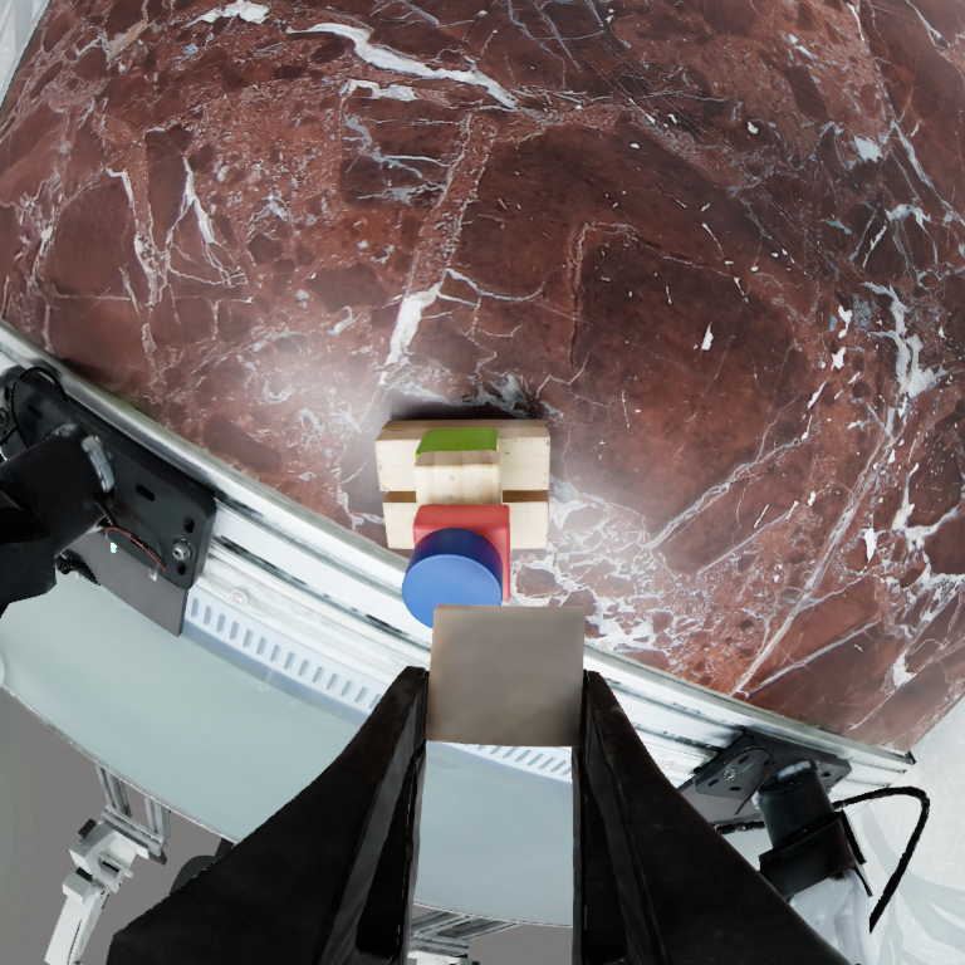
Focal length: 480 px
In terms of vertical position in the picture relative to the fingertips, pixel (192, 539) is further up.
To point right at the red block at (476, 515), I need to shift 1 cm left and 0 cm up.
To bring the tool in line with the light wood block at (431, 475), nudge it left.
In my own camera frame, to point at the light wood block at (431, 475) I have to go up.
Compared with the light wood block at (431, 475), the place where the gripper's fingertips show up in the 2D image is lower.
